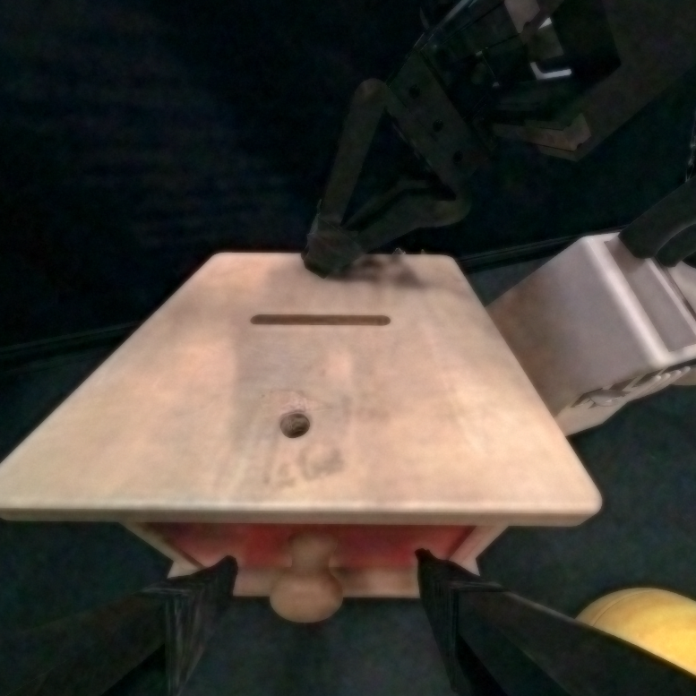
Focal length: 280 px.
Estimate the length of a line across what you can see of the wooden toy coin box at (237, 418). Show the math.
Physical size: about 15.8 cm
Edge pixels: (164, 302), (349, 597)
Apparent size = sqrt((349 - 164)^2 + (597 - 302)^2) = 348 px
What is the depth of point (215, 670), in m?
0.117
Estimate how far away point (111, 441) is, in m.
0.075
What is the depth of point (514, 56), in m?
0.084
